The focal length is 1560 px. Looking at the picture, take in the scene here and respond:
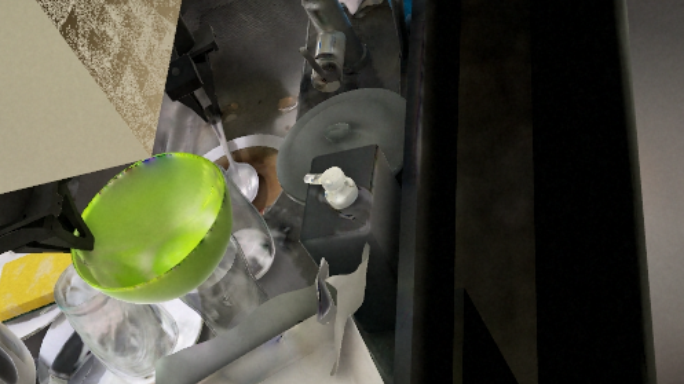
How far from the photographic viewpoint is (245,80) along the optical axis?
200.9 cm

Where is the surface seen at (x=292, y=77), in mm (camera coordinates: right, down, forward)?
(-63, -145, 1981)

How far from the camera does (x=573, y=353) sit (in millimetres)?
1853

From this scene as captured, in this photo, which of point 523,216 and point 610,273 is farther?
point 610,273

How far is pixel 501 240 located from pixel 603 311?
1.110 ft

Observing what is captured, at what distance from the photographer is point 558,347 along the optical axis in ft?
5.85

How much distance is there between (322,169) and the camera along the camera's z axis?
139.0cm

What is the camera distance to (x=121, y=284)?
56.12 inches

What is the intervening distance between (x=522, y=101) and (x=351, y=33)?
1.149ft

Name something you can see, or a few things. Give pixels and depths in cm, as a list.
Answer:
- green bowl [176, 245]: 145.0 cm
- tap [324, 51]: 163.1 cm

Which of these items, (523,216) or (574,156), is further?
(574,156)

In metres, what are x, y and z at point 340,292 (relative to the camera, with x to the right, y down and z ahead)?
(-0.001, 0.081, 1.259)

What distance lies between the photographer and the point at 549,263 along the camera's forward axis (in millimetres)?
1834

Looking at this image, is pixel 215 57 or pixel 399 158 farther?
pixel 215 57

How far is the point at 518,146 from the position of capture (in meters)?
1.89

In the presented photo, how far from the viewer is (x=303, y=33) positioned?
6.493 ft

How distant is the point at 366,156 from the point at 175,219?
208 mm

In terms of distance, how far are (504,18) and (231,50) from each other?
36.0 cm
